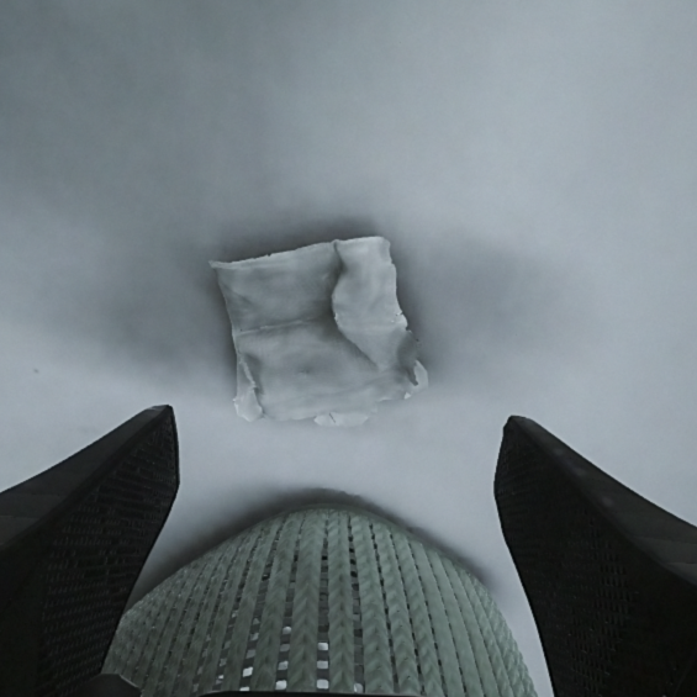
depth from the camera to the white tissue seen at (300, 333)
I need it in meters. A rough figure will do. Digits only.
0.15

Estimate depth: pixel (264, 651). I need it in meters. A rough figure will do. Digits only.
0.16

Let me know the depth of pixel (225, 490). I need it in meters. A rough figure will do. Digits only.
0.21

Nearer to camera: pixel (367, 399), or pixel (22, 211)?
pixel (22, 211)

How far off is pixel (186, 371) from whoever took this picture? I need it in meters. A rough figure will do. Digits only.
0.17

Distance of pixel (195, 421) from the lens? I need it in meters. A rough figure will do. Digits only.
0.18

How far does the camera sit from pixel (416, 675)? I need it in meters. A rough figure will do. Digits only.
0.16

